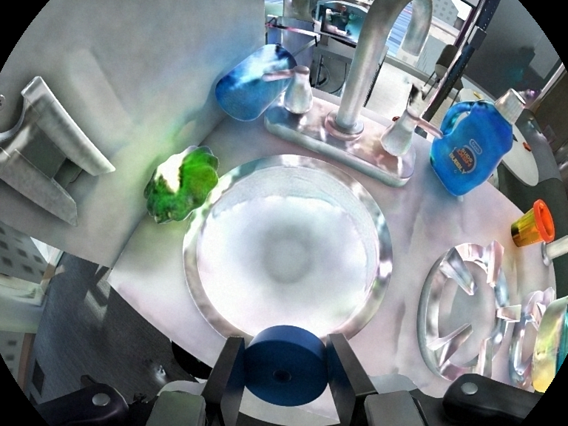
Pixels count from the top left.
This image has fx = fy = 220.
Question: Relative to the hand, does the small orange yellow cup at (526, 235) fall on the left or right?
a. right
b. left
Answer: a

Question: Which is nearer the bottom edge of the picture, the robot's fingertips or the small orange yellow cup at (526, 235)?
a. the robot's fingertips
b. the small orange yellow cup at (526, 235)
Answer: a

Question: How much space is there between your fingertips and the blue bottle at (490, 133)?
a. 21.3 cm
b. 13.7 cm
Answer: a

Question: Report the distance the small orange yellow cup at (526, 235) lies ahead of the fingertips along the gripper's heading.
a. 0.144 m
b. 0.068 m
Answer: b

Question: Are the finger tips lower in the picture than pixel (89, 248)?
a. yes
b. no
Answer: a

